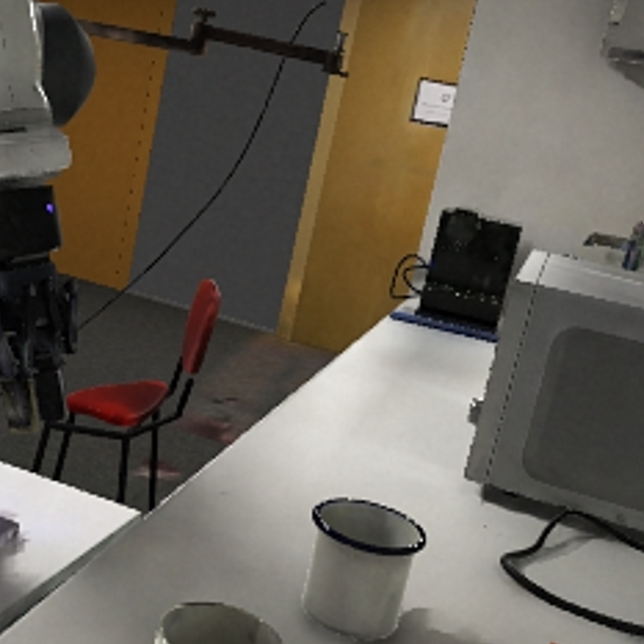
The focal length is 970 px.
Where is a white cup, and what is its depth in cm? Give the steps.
Position in the image: (352, 590)
Edge pixels: (350, 637), (373, 503)
Span in pixels = √((373 − 350)² + (637 − 503)²) = 136 px
Actual span ≈ 11.4 cm
Depth = focal length × actual span ÷ span in pixels = 970 × 11.4 ÷ 136 = 81.3 cm
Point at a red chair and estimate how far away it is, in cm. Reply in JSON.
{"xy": [197, 333], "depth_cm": 249.0}
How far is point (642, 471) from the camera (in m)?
1.046
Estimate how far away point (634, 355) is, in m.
1.035
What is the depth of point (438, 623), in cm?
81.4
